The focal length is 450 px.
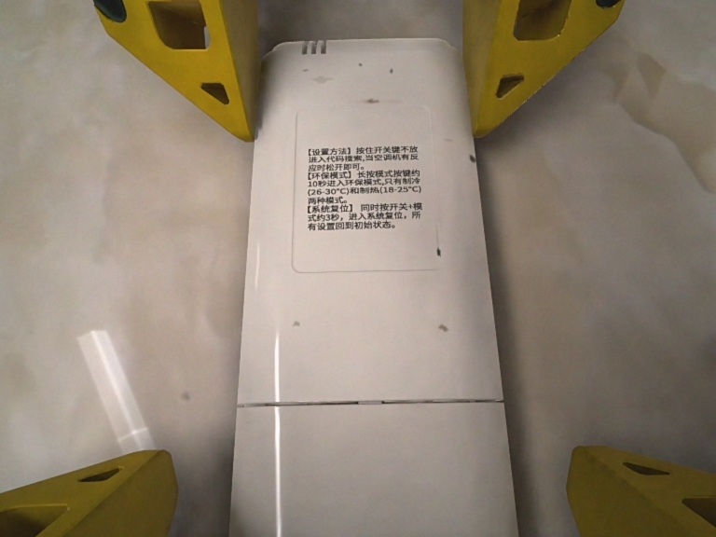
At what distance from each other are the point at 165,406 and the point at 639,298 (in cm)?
11.7

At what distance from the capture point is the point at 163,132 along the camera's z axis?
12.9 cm

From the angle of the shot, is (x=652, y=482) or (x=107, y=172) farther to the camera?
(x=107, y=172)

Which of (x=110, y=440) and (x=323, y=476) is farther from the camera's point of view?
(x=110, y=440)

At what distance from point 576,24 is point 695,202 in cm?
6.2

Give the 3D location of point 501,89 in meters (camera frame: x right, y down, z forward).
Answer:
(0.035, -0.043, 0.109)

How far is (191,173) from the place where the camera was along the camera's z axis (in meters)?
0.125

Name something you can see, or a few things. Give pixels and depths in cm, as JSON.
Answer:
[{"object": "white remote control", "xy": [406, 300], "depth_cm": 9.2}]

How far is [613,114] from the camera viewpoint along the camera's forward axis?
128 millimetres

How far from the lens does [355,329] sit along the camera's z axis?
0.090m

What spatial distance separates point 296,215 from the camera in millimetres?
99

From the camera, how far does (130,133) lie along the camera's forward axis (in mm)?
129

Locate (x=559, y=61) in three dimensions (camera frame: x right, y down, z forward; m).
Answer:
(0.043, -0.045, 0.097)

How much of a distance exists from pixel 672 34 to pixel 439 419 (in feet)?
0.451

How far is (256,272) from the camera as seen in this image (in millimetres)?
97

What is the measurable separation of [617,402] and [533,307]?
28 mm

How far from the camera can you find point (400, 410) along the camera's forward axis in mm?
85
